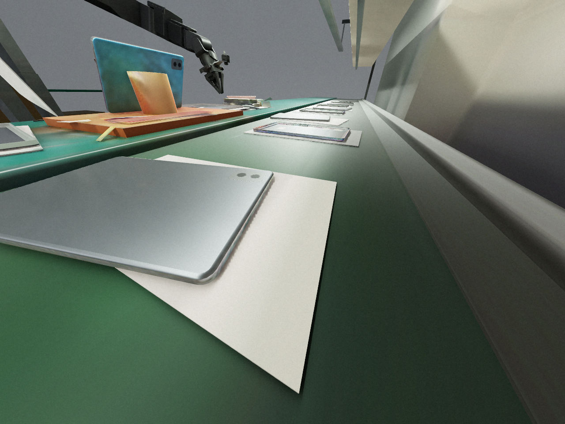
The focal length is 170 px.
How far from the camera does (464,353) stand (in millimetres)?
80

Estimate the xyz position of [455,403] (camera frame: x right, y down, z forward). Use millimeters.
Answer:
(69, 77, 67)

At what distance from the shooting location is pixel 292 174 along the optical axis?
0.248 metres

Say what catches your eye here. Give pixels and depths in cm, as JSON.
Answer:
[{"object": "grey panel", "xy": [196, 200], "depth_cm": 16.4}, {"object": "framed panel", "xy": [11, 137], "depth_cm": 29.0}, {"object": "display panel", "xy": [324, 132], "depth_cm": 48.6}, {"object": "flat strip", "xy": [128, 121], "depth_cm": 36.3}, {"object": "white sheet", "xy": [28, 92], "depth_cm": 29.3}, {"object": "open cylinder", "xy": [157, 97], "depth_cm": 46.2}]

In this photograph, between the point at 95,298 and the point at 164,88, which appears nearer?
the point at 95,298

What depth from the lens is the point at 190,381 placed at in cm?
7.0

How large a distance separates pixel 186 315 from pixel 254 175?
0.533 feet

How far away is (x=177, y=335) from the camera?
83 millimetres

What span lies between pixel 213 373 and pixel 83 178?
26.6cm

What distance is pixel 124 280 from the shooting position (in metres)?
0.106

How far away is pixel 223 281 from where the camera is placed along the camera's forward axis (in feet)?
0.341

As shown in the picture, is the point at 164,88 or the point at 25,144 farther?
the point at 164,88

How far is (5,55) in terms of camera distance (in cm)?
62.4

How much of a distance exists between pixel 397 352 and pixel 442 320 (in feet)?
0.117

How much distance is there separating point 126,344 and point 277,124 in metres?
0.635

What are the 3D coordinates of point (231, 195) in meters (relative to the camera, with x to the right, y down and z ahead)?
(-0.052, -0.017, 0.172)

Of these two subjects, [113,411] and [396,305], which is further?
[396,305]

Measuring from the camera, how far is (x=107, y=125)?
333mm
